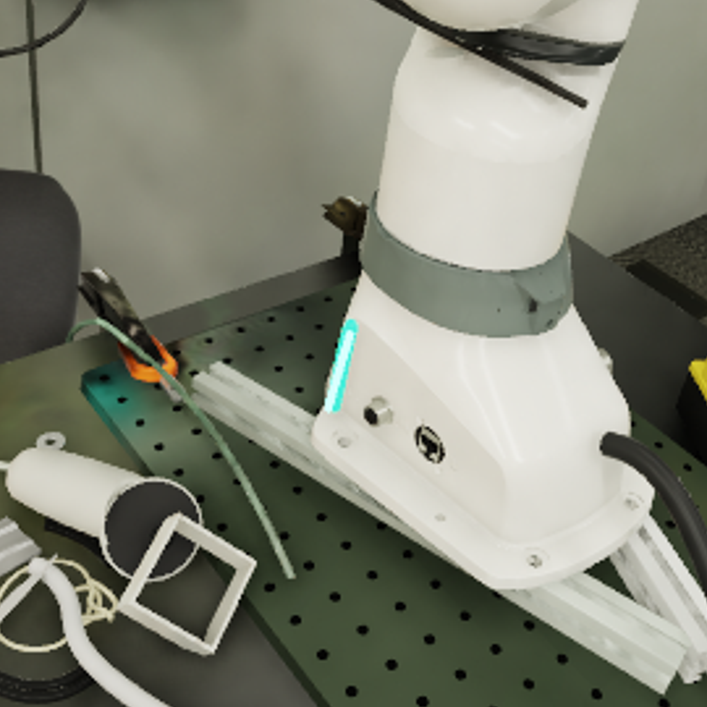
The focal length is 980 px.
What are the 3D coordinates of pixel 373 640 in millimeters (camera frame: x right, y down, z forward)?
(12, 149, 539)

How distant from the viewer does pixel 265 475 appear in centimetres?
62.2

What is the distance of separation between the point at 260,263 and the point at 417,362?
44.93 inches

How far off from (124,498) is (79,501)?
0.90 inches

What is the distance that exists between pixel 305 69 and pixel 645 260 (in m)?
1.295

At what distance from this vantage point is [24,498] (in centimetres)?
58.0

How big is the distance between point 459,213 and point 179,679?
272 mm

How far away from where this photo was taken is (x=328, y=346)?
724 mm

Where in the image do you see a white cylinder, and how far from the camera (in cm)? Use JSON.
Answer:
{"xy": [74, 488], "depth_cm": 56.5}

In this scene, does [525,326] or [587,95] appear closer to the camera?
[587,95]

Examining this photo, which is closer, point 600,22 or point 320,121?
point 600,22

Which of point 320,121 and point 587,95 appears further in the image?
point 320,121

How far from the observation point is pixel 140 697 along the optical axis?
1.591 ft

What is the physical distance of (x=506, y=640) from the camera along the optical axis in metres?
0.545

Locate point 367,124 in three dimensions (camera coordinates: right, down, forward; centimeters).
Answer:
(2.4, -38.6, 163.2)

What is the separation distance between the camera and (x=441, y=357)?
0.543 meters

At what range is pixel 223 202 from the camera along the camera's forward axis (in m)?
1.534

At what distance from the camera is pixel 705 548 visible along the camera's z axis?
0.486m
